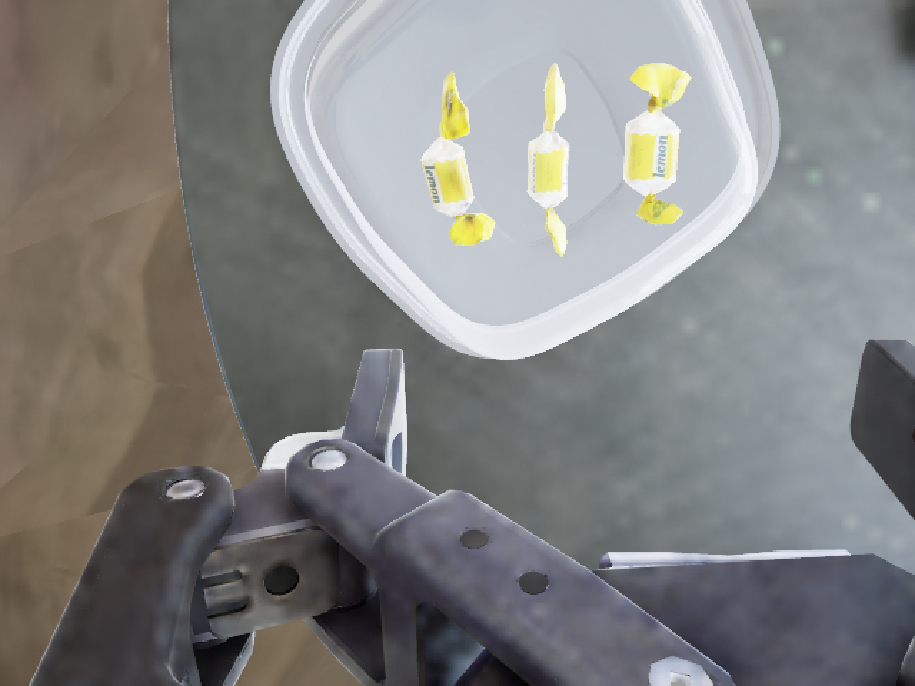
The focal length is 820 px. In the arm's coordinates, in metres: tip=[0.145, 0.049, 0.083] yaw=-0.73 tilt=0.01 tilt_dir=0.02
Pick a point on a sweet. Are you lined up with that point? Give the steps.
Sweet: pixel (551, 186)
Going straight down, the gripper lands at: (552, 214)
Offset right in the picture ~ -0.001 m
Offset up in the picture ~ 0.010 m
Picture right, in the arm's axes = (cos(yaw), sin(yaw)) = (cos(-0.73), sin(-0.73)) = (0.745, -0.667)
Picture up, in the arm's axes = (-sin(yaw), cos(yaw)) = (0.667, 0.745)
Move = offset right * picture right + offset up * picture up = -0.001 * (0.745, -0.667) + 0.010 * (0.667, 0.745) = (0.006, 0.008) m
Goal = tip + move = (0.145, 0.049) + (0.006, 0.008) = (0.151, 0.057) m
Distance to move = sqrt(0.006**2 + 0.008**2) = 0.010 m
Lined up (within 0.02 m)? 0.010 < 0.02, so yes
